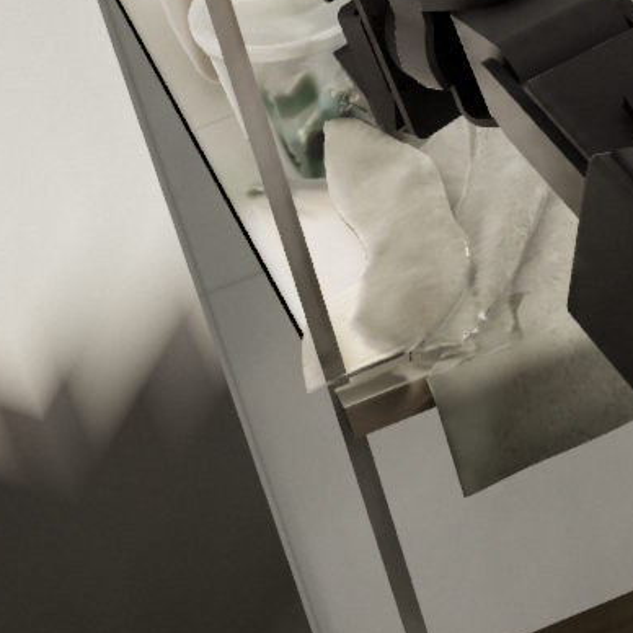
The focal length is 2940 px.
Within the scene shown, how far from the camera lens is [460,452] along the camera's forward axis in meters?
1.475

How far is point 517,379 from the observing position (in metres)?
1.465

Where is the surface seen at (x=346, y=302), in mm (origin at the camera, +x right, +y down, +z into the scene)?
(16, -7, 1519)

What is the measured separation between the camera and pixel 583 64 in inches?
51.62

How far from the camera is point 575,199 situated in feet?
4.267

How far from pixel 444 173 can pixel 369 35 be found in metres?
0.133

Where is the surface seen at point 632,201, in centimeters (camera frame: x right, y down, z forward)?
(12.8, -4.6, 118.5)

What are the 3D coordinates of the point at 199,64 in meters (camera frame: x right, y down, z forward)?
(-0.068, -0.147, 1.715)

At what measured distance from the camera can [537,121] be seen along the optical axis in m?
1.302

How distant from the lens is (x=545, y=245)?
1505 mm

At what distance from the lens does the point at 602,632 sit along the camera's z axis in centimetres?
236.7

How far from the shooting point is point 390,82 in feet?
4.837

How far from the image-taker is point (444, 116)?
1.492 m

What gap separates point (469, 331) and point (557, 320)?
1.75 inches
